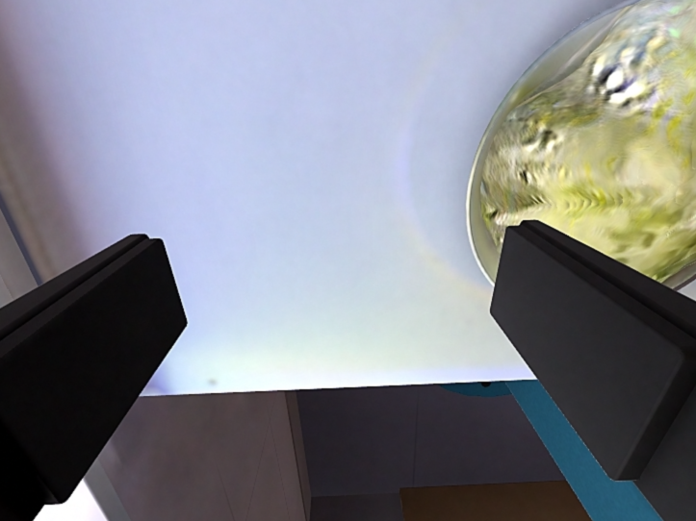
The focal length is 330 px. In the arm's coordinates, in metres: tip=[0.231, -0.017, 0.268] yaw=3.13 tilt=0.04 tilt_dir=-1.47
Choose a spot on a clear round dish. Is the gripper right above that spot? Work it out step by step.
Clear round dish: pixel (534, 80)
Where the gripper would land: (339, 172)
Error right in the image ≈ 0.107 m
Error up in the image ≈ 0.049 m
Image right, in the arm's axes = (cos(yaw), sin(yaw)) = (cos(3.13), sin(3.13)) = (-1.000, 0.012)
Image up, in the arm's axes = (-sin(yaw), cos(yaw)) = (-0.012, -1.000)
Move = error right * image right + error up * image up = 0.107 * (-1.000, 0.012) + 0.049 * (-0.012, -1.000) = (-0.108, -0.048) m
Target = tip + move = (0.231, -0.017) + (-0.108, -0.048) = (0.123, -0.065) m
Length of the move = sqrt((-0.108)^2 + (-0.048)^2) = 0.118 m
Lined up (within 0.02 m)? 0.118 >= 0.02, so no
